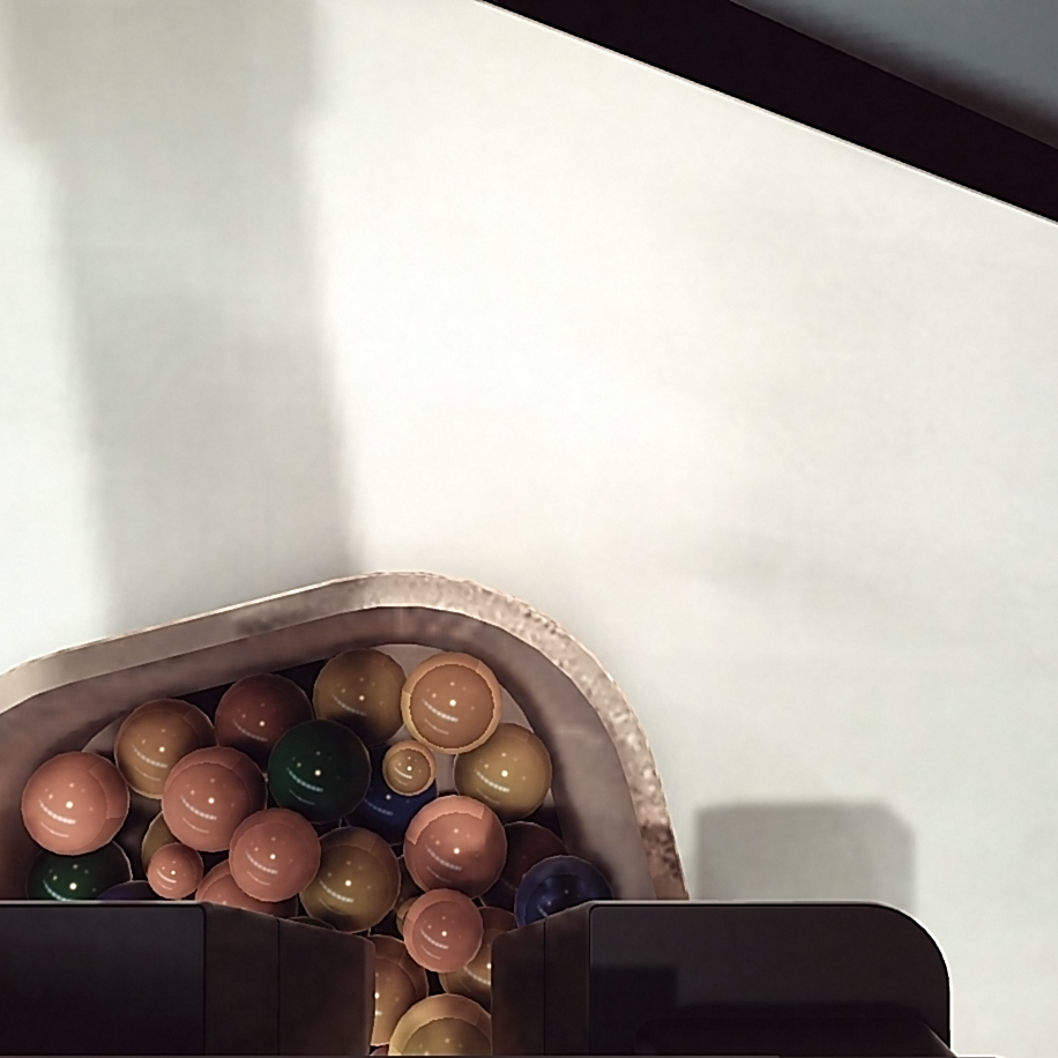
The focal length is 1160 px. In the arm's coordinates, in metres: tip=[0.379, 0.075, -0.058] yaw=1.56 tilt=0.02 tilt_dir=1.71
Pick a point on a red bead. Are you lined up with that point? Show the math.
Red bead: at (453, 921)
Spot straight below the gripper: (435, 932)
Error right in the image: about 0.003 m
Error up in the image: about 0.001 m
Image right, in the arm's axes = (cos(yaw), sin(yaw)) = (cos(1.56), sin(1.56)) = (0.011, 1.000)
Image up, in the arm's axes = (-sin(yaw), cos(yaw)) = (-1.000, 0.011)
Move = error right * image right + error up * image up = 0.003 * (0.011, 1.000) + 0.001 * (-1.000, 0.011) = (-0.001, 0.003) m
New position = tip + move = (0.379, 0.075) + (-0.001, 0.003) = (0.378, 0.078) m
Distance to move = sqrt((-0.001)^2 + 0.003^2) = 0.003 m
Lined up (within 0.02 m)? 0.003 < 0.02, so yes
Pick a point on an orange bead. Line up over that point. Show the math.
Orange bead: at (432, 692)
Spot straight below the gripper: (435, 932)
Error right in the image: about 0.000 m
Error up in the image: about 0.036 m
Image right, in the arm's axes = (cos(yaw), sin(yaw)) = (cos(1.56), sin(1.56)) = (0.011, 1.000)
Image up, in the arm's axes = (-sin(yaw), cos(yaw)) = (-1.000, 0.011)
Move = error right * image right + error up * image up = 0.000 * (0.011, 1.000) + 0.036 * (-1.000, 0.011) = (-0.036, 0.000) m
New position = tip + move = (0.379, 0.075) + (-0.036, 0.000) = (0.343, 0.075) m
Distance to move = sqrt((-0.036)^2 + 0.000^2) = 0.036 m
Already lined up (within 0.02 m)? 0.036 >= 0.02, so no
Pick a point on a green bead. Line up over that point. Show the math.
Green bead: at (329, 773)
Spot straight below the gripper: (435, 932)
Error right in the image: about -0.017 m
Error up in the image: about 0.023 m
Image right, in the arm's axes = (cos(yaw), sin(yaw)) = (cos(1.56), sin(1.56)) = (0.011, 1.000)
Image up, in the arm's axes = (-sin(yaw), cos(yaw)) = (-1.000, 0.011)
Move = error right * image right + error up * image up = -0.017 * (0.011, 1.000) + 0.023 * (-1.000, 0.011) = (-0.023, -0.017) m
New position = tip + move = (0.379, 0.075) + (-0.023, -0.017) = (0.356, 0.058) m
Distance to move = sqrt((-0.023)^2 + (-0.017)^2) = 0.029 m
Already lined up (within 0.02 m)? 0.029 >= 0.02, so no
